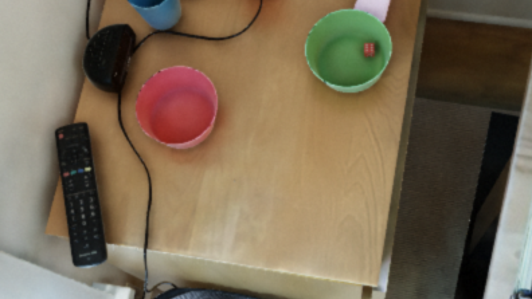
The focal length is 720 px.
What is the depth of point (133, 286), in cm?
150.1
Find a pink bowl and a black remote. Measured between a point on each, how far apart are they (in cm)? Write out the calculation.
Pink bowl: pixel (163, 101), depth ≈ 106.3 cm
Black remote: pixel (93, 243), depth ≈ 99.7 cm
Gap in the image plane ≈ 22.6 cm
Depth gap = 106.3 - 99.7 = 6.6 cm
Straight-line distance = sqrt(gap in the image plane^2 + depth gap^2) = sqrt(22.6^2 + 6.6^2) = 23.5 cm
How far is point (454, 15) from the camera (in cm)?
185.2
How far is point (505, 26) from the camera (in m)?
1.842
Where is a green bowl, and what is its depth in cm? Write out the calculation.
Position in the image: (343, 54)
Edges: (319, 78), (378, 19)
Size in pixels = sqrt((378 - 319)^2 + (78 - 19)^2) = 83 px
Real size ≈ 11.6 cm
Depth = focal length * real size / size in pixels = 720 * 11.6 / 83 = 100.6 cm
